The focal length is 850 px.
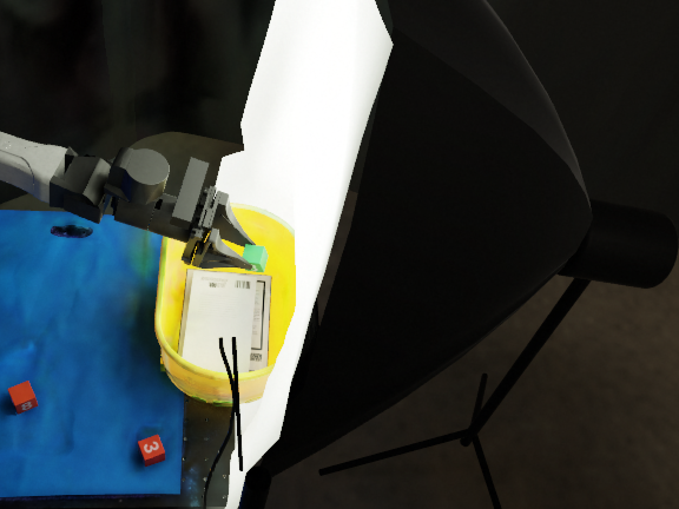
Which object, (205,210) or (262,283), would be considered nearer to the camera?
(205,210)

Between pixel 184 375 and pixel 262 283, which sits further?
pixel 262 283

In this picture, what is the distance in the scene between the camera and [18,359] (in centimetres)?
125.6

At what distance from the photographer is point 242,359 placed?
1.253 meters

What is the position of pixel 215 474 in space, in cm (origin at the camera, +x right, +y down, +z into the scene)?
(-17.8, 31.3, 120.9)

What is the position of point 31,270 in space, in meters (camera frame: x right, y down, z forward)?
(-0.489, 0.025, 1.344)

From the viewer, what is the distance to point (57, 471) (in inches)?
45.94

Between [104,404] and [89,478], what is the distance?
4.46 inches

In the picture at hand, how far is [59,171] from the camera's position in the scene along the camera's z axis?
114.4 centimetres

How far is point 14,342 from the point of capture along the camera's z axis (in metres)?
1.271

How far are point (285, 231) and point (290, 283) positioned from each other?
89mm

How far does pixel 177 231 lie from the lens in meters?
1.158

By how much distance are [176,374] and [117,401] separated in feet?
0.350

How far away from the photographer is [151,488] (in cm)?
117.6

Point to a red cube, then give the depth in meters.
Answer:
(19, 397), 1.193 meters

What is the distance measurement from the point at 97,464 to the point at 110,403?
0.095 m

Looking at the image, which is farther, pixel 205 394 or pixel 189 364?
pixel 205 394

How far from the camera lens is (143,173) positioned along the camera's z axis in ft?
3.564
